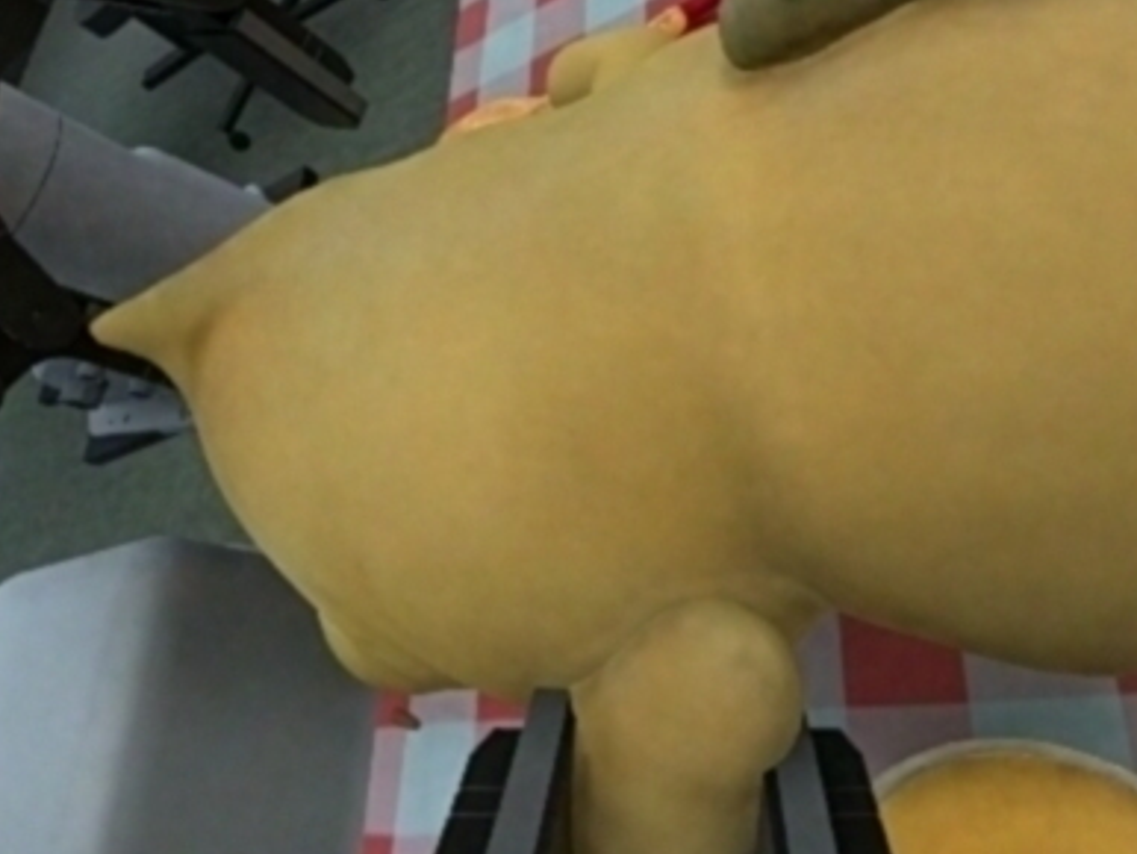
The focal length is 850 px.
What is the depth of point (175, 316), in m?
0.139
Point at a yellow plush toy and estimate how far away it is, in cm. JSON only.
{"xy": [1120, 207], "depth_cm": 7.9}
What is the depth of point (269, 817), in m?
0.501
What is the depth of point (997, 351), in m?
0.083
